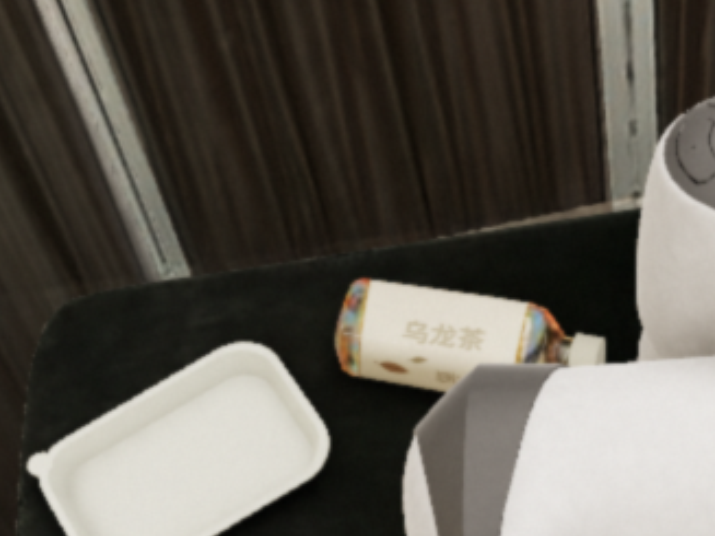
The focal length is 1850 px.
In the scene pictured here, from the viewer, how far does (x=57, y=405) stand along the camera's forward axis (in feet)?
4.477

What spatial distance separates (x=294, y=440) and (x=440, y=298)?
0.146 m

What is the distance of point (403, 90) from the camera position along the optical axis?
1.897 meters

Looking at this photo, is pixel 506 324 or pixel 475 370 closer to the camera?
pixel 475 370

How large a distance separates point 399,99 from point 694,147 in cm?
130.2

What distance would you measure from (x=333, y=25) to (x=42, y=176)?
31.7 cm

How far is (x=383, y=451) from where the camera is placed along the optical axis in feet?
4.257

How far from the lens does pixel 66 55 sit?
1732mm

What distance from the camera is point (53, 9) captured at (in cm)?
168.4

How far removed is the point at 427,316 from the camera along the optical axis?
50.51 inches

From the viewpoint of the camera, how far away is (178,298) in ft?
4.610

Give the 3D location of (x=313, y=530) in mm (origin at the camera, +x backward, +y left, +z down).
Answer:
(-1270, 30, 181)

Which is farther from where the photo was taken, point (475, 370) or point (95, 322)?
point (95, 322)

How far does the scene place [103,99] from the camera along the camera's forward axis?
5.887ft

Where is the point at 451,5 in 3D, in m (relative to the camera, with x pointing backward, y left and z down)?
(-1.816, -0.092, -0.257)

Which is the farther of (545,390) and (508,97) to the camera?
(508,97)

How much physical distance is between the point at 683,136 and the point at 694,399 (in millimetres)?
89
